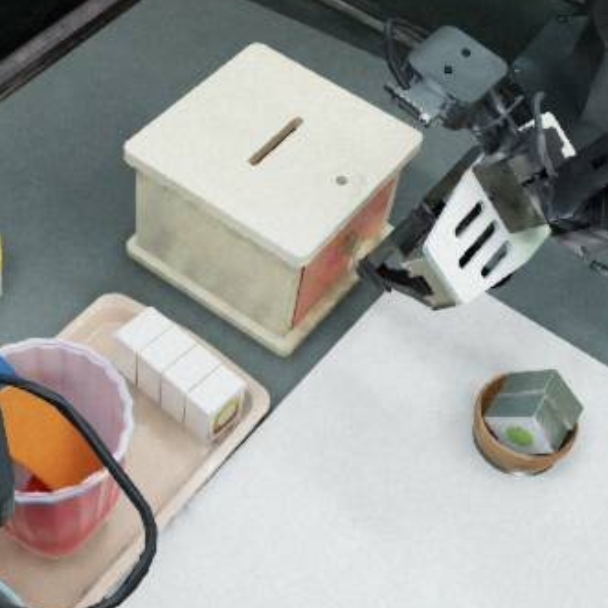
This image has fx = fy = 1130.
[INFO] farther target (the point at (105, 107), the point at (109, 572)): the point at (105, 107)
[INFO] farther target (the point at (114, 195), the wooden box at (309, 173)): the point at (114, 195)
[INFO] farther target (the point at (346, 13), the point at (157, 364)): the point at (346, 13)
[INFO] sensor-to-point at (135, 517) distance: 70 centimeters
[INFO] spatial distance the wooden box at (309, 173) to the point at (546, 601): 31 centimeters
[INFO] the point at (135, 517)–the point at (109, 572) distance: 5 centimeters
